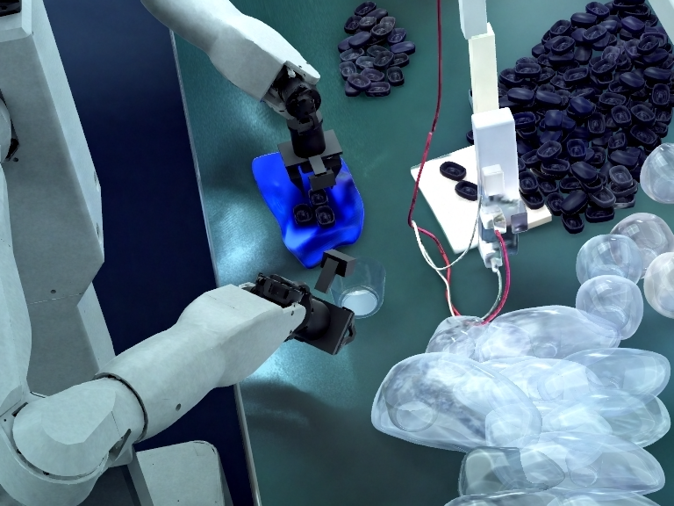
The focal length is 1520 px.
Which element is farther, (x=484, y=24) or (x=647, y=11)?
(x=647, y=11)

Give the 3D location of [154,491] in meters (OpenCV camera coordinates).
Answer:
(-0.357, 0.465, 2.972)

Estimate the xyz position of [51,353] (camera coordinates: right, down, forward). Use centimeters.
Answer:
(-44.1, 15.5, 235.2)

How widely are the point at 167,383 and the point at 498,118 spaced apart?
736 millimetres

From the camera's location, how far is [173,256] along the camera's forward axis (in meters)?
3.81

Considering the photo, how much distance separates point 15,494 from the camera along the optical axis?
168.9 cm

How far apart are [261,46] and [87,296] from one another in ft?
1.65

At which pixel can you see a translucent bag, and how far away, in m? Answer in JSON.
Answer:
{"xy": [499, 414], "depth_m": 2.205}

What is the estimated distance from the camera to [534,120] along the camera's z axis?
273.9cm

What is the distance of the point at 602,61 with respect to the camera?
9.327ft

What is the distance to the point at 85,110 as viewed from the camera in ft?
14.10

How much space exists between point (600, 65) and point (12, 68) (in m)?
1.25

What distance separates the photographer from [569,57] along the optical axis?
2880mm

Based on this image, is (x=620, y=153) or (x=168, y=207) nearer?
(x=620, y=153)

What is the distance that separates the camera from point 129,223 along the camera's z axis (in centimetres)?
392.2

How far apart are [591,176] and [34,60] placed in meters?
1.03

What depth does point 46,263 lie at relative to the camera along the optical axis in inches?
87.72

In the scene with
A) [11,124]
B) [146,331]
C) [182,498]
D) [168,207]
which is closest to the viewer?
[11,124]
